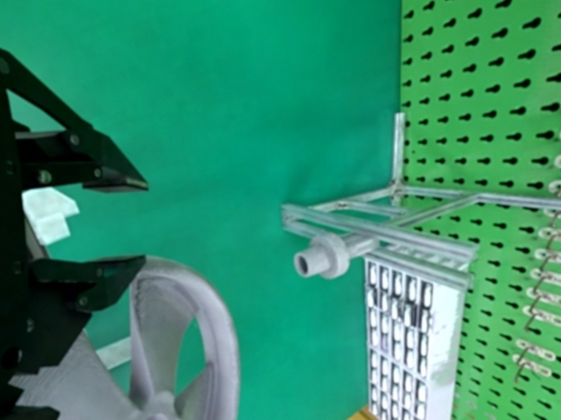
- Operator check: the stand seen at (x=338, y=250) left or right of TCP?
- right
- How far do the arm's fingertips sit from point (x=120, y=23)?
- approx. 43.9 cm
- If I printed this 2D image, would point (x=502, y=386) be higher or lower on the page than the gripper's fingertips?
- lower
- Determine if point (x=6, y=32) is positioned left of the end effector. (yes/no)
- yes
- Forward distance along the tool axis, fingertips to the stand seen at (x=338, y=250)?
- approx. 24.7 cm
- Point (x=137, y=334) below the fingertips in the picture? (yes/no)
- yes
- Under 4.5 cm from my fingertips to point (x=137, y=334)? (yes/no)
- no
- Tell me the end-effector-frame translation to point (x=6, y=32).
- left by 28.2 cm, up by 25.1 cm and forward by 19.0 cm
